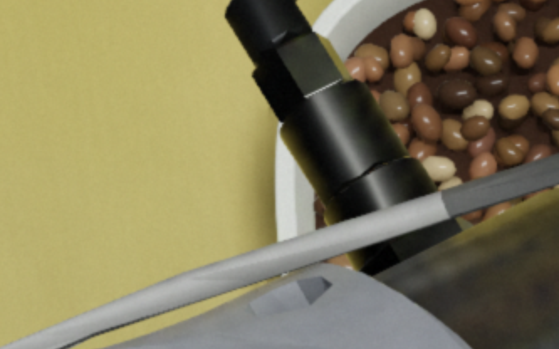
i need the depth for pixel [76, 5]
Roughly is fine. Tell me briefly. 60 cm, roughly.
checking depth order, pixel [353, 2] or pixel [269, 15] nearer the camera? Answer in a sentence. The closer one is pixel [269, 15].
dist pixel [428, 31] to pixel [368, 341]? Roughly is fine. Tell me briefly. roughly 31 cm
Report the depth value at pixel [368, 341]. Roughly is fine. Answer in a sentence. Pixel [368, 341] sits about 27 cm away.
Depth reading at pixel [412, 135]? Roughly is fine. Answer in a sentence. The depth is 58 cm.
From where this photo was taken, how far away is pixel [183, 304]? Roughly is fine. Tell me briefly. Approximately 29 cm.
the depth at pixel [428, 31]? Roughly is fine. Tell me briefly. Depth: 58 cm.
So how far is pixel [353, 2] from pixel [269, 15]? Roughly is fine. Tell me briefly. Approximately 26 cm.
